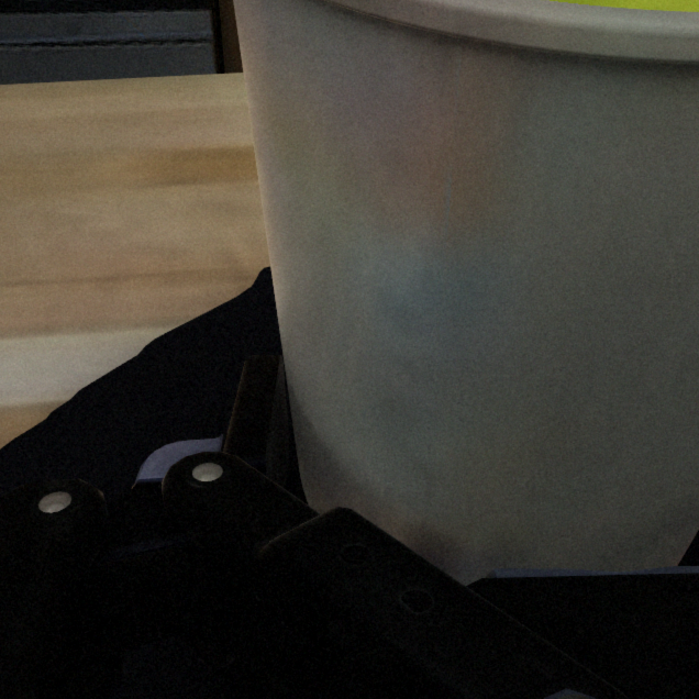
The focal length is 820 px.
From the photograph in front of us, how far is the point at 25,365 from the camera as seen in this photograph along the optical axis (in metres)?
0.225

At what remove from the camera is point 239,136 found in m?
0.322

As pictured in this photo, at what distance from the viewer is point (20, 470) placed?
18.9cm

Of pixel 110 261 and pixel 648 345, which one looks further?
pixel 110 261

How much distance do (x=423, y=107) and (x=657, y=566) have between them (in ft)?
0.316

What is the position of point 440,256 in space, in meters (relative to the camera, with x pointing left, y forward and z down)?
(-0.010, 0.090, -0.010)

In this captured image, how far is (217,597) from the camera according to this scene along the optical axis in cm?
11.1

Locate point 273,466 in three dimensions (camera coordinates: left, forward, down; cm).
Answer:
(1.2, 12.7, 1.8)

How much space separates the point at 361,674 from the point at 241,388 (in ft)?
0.174

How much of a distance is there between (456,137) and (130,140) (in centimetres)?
26.6

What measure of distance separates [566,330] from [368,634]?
3.9 cm

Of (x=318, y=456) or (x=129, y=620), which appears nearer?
(x=129, y=620)

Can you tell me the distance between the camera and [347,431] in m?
0.125

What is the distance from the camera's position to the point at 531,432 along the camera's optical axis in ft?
0.346

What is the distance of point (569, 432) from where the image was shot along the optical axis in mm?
105

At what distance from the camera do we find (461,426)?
0.108 meters

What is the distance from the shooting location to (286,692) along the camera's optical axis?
9.5 centimetres

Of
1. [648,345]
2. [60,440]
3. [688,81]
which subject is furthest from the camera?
[60,440]

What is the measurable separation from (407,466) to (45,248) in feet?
0.615

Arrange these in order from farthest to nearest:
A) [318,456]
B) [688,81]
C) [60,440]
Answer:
1. [60,440]
2. [318,456]
3. [688,81]

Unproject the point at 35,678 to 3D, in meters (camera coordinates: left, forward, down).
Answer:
(0.030, 0.079, 0.031)

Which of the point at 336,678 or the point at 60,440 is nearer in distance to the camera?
the point at 336,678

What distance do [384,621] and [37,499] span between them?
5.0 centimetres
